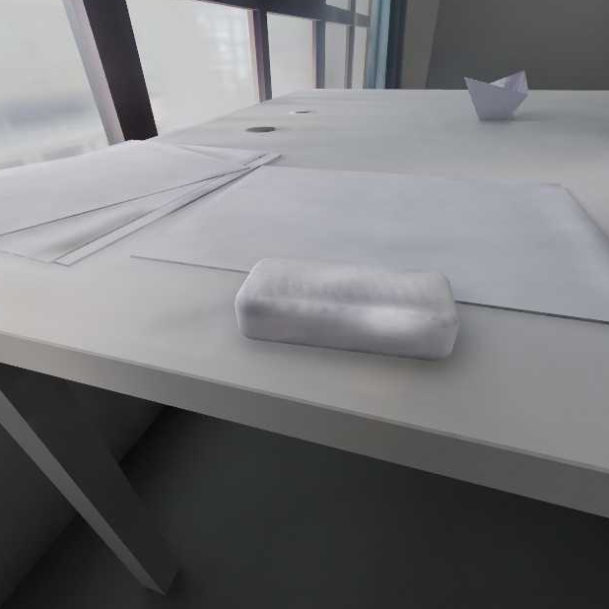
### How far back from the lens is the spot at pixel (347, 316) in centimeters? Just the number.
13.8

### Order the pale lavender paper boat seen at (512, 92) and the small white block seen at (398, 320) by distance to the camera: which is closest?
small white block

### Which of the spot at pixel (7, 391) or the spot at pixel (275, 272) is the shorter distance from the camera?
spot at pixel (275, 272)

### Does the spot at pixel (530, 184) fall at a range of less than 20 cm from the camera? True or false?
False.

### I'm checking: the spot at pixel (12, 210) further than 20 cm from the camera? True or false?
True.

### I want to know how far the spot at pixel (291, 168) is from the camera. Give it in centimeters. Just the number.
38.1

